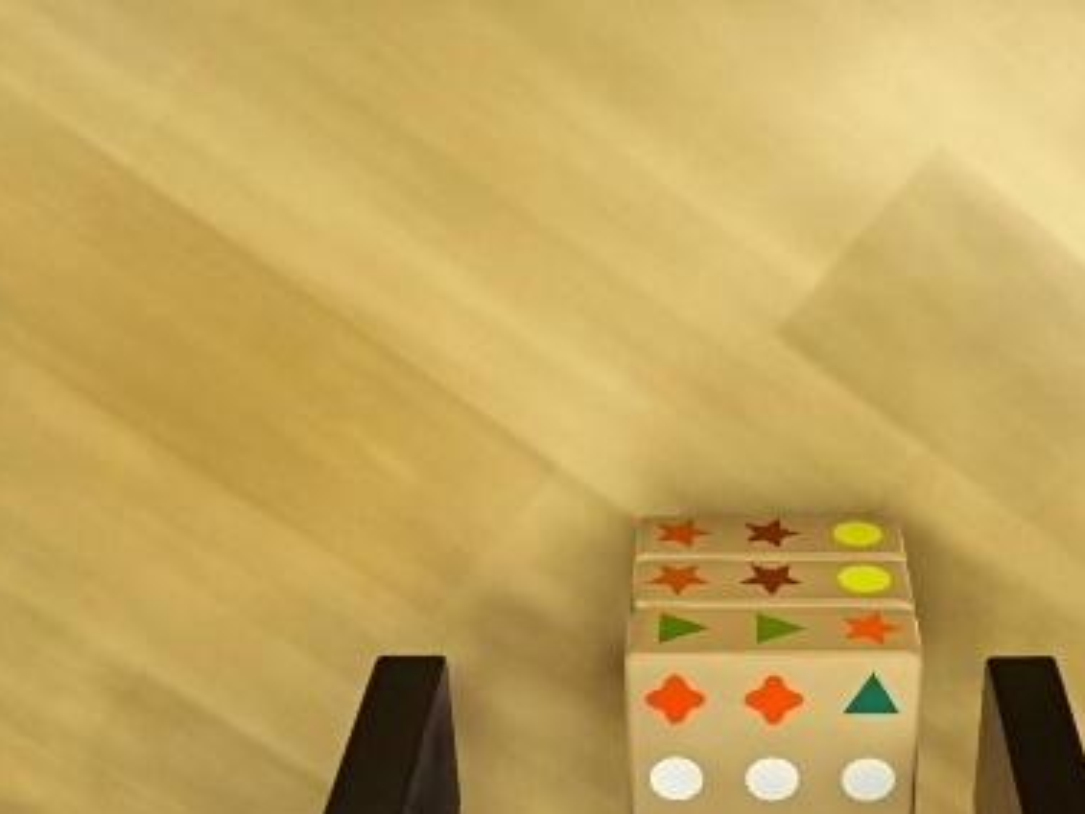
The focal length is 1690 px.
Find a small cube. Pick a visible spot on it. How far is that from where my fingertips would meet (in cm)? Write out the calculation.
Where the fingertips would meet: at (717, 720), depth ≈ 19.1 cm
Small cube: at (738, 677), depth ≈ 16.9 cm
Ahead = object depth - fingertip depth = 16.9 - 19.1 = -2.2 cm
Right of the fingertips ≈ 0.2 cm
Down from the fingertips ≈ -0.8 cm
Straight-line distance = sqrt(ahead^2 + right^2 + down^2) = sqrt((-2.2)^2 + 0.2^2 + (-0.8)^2) = 2.3 cm
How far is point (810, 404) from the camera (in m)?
0.188
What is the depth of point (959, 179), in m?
0.177
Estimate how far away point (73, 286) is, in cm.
18.3
